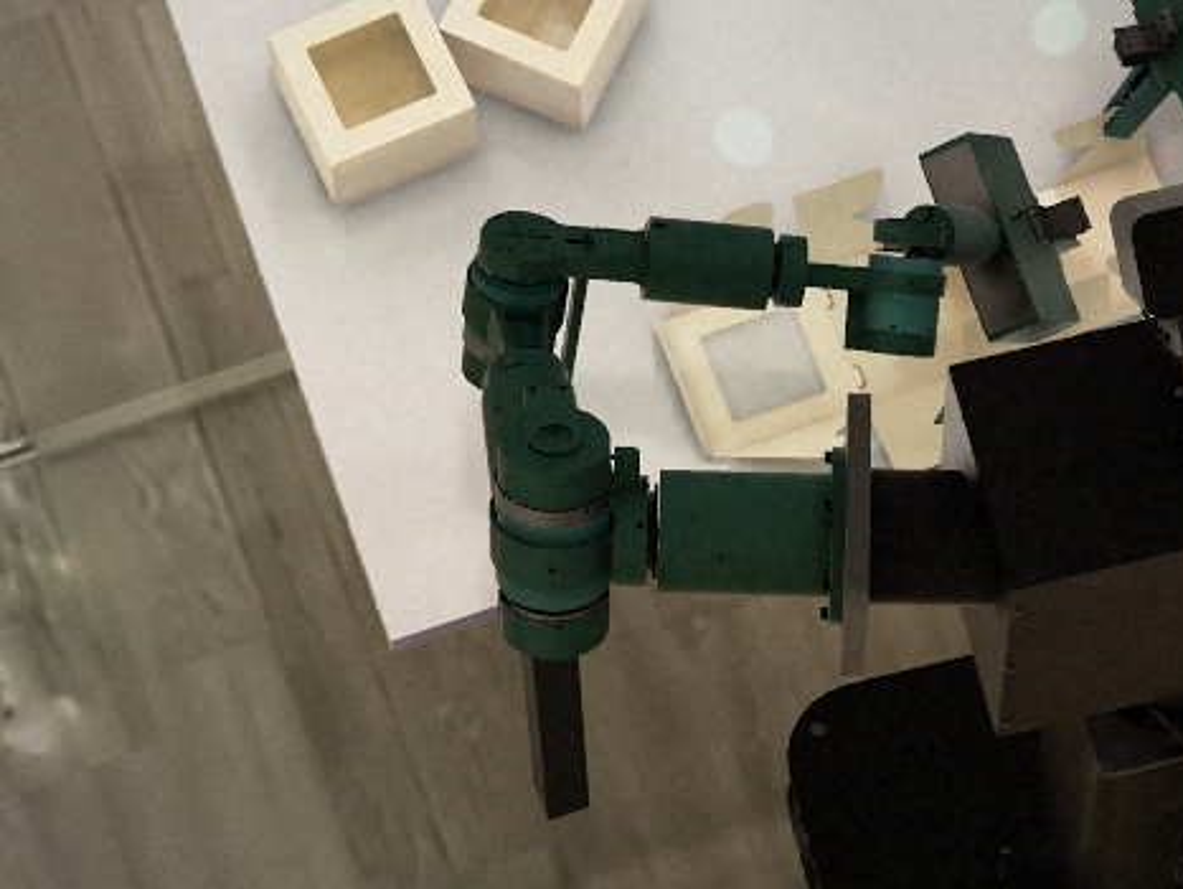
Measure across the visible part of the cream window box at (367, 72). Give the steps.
True size ~ 14.2 cm
Endpoints: (340, 8), (411, 178)
Apparent size = sqrt((411 - 340)**2 + (178 - 8)**2) = 184 px
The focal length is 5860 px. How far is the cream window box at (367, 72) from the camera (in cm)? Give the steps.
Depth = focal length * true size / apparent size = 5860 * 14.2 / 184 = 452.2 cm
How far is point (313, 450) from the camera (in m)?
5.346
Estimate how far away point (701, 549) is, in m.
3.813
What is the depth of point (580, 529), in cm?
380.7
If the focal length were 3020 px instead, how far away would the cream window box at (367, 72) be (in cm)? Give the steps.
Depth = focal length * true size / apparent size = 3020 * 14.2 / 184 = 233.1 cm
